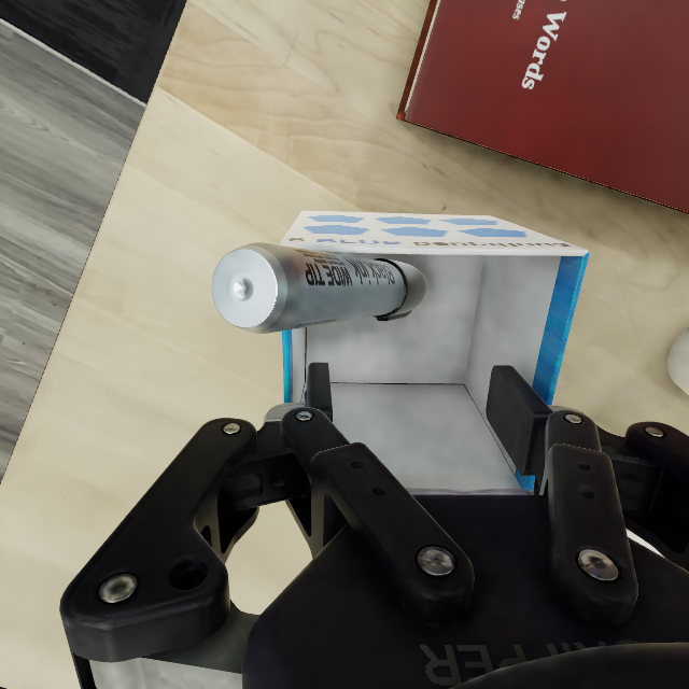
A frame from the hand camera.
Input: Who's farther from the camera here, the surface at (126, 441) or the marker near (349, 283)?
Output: Probably the surface at (126, 441).
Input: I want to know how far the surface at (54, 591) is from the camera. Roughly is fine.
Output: I'd estimate 36 cm.
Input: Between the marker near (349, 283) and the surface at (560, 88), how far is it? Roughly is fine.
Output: About 16 cm apart.
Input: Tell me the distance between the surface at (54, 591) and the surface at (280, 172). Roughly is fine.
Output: That's roughly 36 cm.
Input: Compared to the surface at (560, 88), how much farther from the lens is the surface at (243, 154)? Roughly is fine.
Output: It's 4 cm farther away.
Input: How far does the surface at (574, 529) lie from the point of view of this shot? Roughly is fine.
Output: The surface at (574, 529) sits about 8 cm away.
